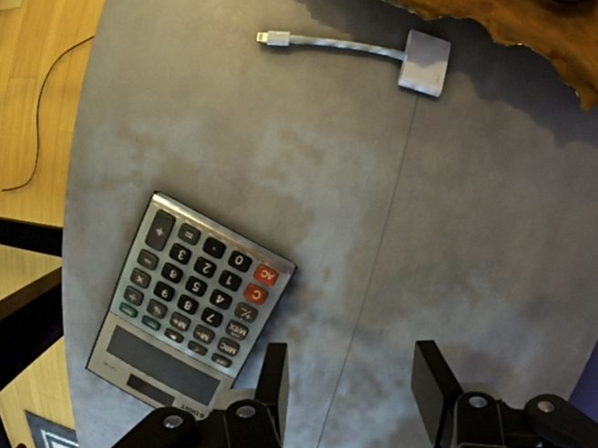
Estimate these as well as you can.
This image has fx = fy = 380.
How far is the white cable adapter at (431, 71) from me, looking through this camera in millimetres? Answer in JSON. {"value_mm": 204}
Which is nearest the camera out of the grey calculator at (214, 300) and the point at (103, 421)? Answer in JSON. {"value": "grey calculator at (214, 300)"}
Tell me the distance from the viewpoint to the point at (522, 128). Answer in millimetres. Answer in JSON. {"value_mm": 217}
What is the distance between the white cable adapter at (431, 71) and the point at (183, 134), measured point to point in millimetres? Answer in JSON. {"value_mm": 157}
